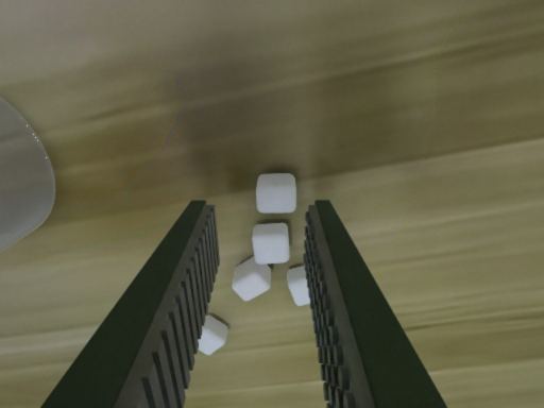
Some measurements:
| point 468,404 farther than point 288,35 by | 9.7 centimetres |
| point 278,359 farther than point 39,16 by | 8.2 centimetres |
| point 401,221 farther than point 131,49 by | 3.0 centimetres |
